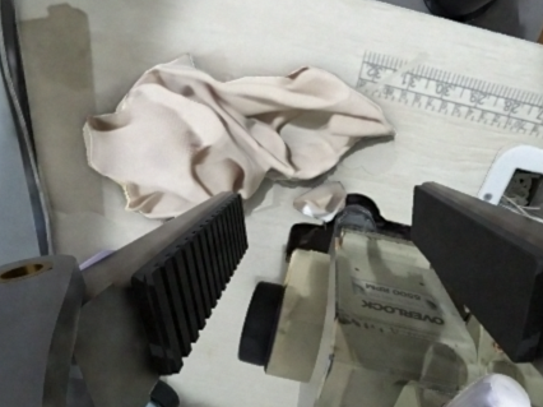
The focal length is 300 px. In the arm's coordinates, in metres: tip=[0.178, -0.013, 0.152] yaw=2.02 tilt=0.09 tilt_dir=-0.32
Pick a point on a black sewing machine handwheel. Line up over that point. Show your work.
Black sewing machine handwheel: pixel (265, 308)
Going straight down, the gripper lands at: (332, 157)
Gap right in the picture: about -0.046 m
Gap up in the picture: about -0.088 m
Picture right, in the arm's axes = (cos(yaw), sin(yaw)) = (cos(2.02), sin(2.02)) = (-0.434, 0.901)
Picture up, in the arm's axes = (-sin(yaw), cos(yaw)) = (-0.901, -0.434)
Move = gap right * picture right + gap up * picture up = -0.046 * (-0.434, 0.901) + (-0.088) * (-0.901, -0.434) = (0.099, -0.003) m
Target = tip + move = (0.178, -0.013) + (0.099, -0.003) = (0.277, -0.016) m
Distance to move = sqrt(0.099^2 + (-0.003)^2) = 0.099 m
Lined up before moving (within 0.02 m)? 0.099 >= 0.02, so no
